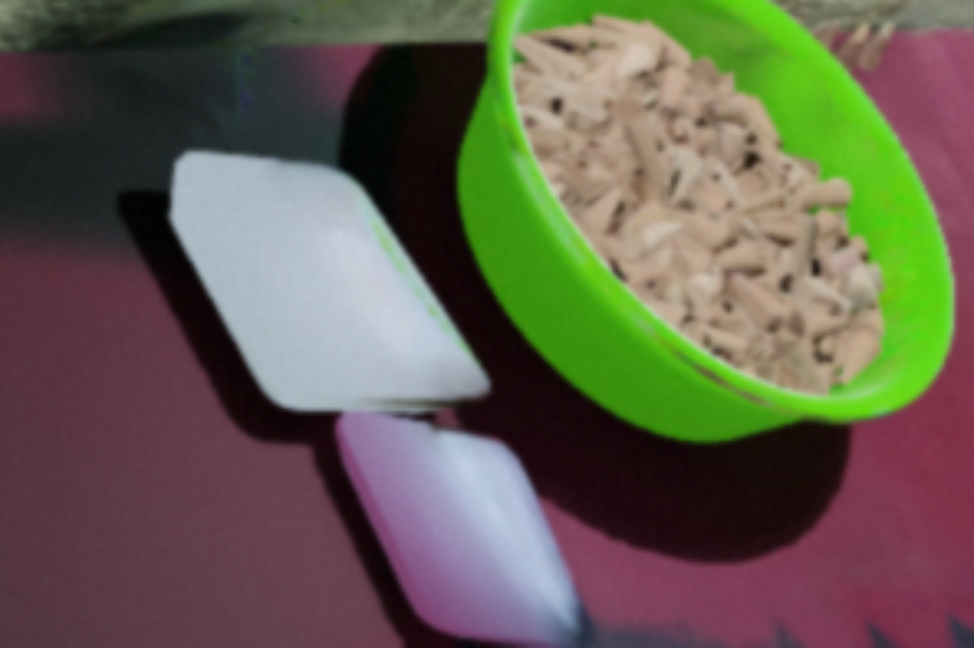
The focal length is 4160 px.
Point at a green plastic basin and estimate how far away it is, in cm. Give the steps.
Position in the image: (890, 192)
Endpoints: (493, 13), (891, 410)
Size in pixels = √((891 - 493)² + (410 - 13)²) = 562 px
True size ≈ 28.4 cm
Distance = focal length · true size / size in pixels = 4160 · 28.4 / 562 = 210.2 cm
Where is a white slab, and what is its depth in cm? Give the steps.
Position in the image: (343, 340)
Endpoints: (223, 154), (394, 410)
Size in pixels = √((394 - 223)² + (410 - 154)²) = 308 px
True size ≈ 14.8 cm
Distance = focal length · true size / size in pixels = 4160 · 14.8 / 308 = 199.9 cm
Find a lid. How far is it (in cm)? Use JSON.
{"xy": [462, 547], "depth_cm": 196.1}
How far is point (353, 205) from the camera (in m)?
2.034
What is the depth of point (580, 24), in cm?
221.0
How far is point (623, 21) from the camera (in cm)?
222.3
